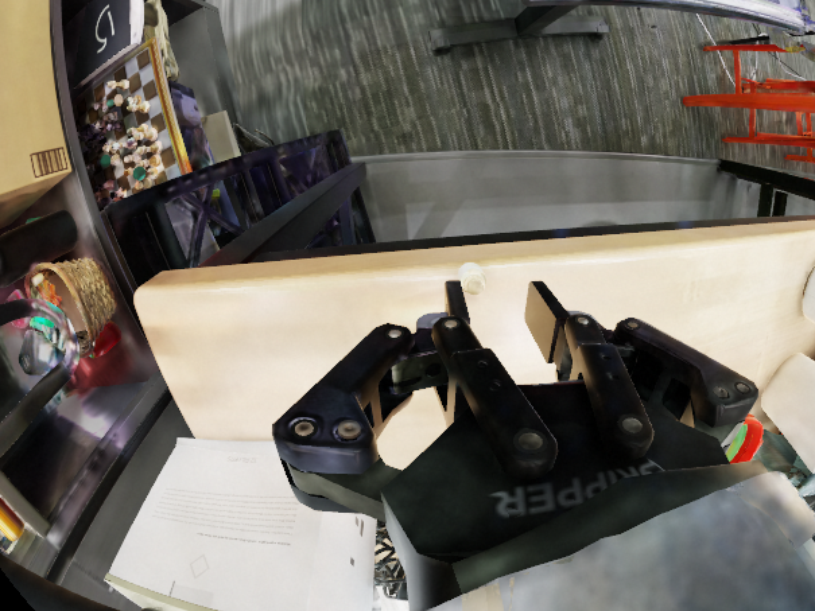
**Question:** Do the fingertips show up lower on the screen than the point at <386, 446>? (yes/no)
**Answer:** no

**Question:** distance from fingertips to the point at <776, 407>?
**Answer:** about 382 millimetres

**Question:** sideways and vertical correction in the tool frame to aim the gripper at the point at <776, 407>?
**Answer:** right: 346 millimetres and down: 162 millimetres

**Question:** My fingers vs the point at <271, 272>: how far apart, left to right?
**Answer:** left: 127 millimetres

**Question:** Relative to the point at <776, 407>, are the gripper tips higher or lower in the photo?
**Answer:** higher

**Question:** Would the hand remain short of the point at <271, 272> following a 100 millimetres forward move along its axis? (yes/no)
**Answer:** no

